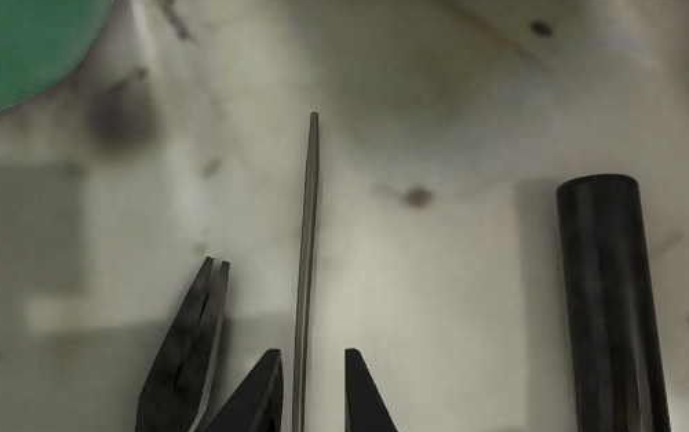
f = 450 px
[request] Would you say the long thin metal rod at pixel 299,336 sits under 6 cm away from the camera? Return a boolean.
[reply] false
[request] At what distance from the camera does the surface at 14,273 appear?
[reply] approx. 14.7 cm
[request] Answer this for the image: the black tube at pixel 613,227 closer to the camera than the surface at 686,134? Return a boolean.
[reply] true
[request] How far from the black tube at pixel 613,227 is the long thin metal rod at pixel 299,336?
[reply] approx. 9.5 cm
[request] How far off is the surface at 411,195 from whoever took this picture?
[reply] approx. 15.0 cm
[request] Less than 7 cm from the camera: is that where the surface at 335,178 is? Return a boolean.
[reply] false
